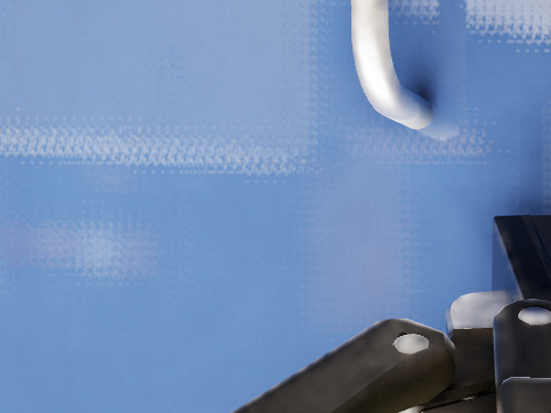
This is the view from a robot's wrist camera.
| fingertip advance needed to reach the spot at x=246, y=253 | 0.03 meters |
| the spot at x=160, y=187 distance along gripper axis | 0.04 meters |
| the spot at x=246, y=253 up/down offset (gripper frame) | down by 0.01 meters |
